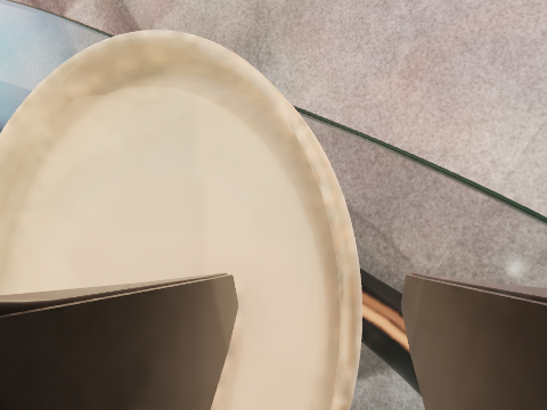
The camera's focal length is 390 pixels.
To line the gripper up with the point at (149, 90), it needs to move 7.2 cm to the left.
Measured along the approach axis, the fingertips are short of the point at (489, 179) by 33.2 cm.
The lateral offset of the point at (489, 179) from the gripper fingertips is 19.5 cm to the right.
